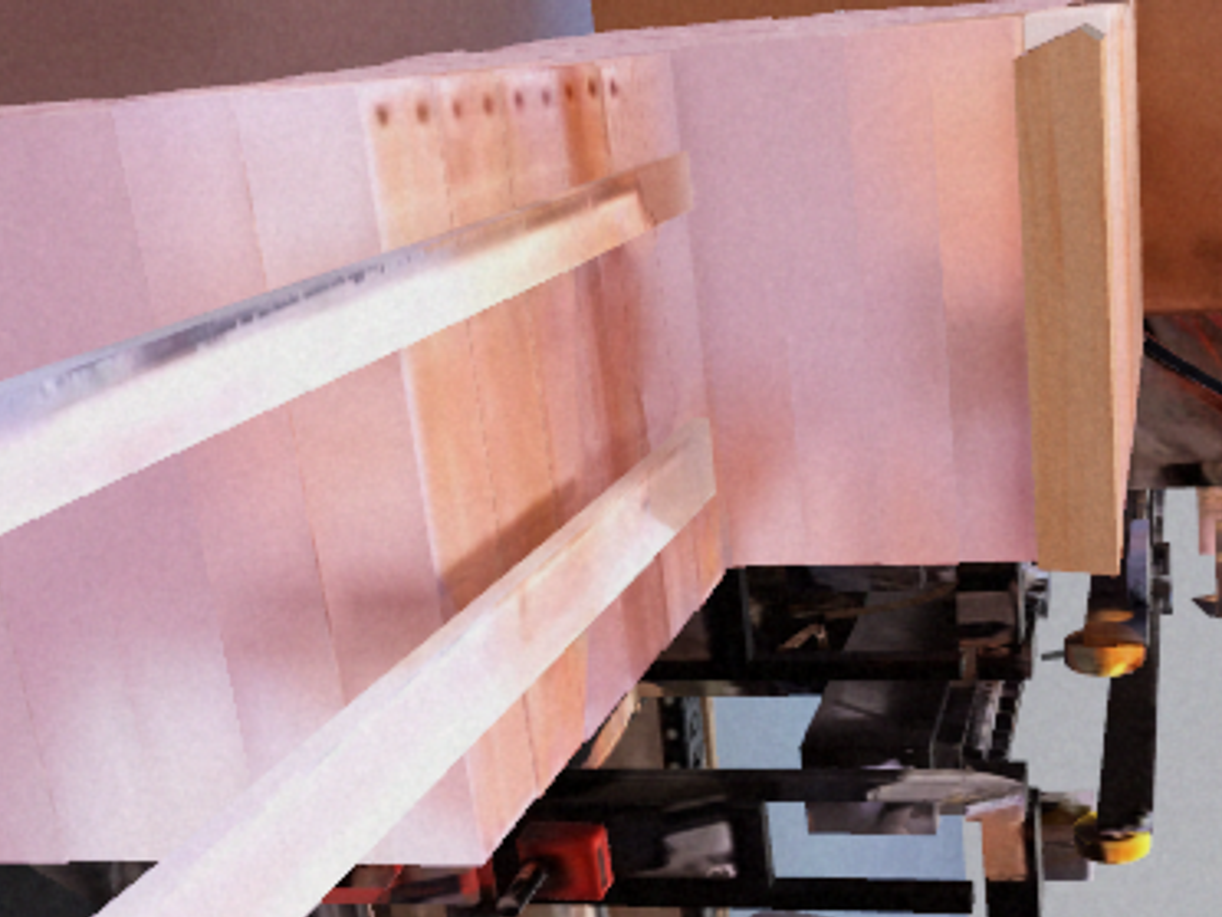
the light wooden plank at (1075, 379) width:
0.029 m
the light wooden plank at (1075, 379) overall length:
0.180 m
